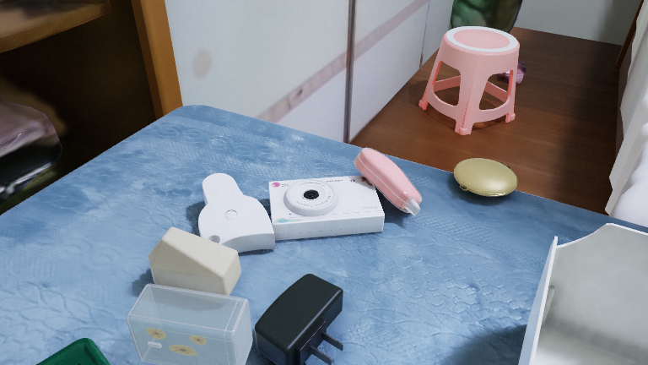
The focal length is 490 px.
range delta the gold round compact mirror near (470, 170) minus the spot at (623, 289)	152 millimetres
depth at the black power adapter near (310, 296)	322 millimetres
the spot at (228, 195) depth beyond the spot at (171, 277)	63 millimetres
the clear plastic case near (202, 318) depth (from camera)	280 millimetres
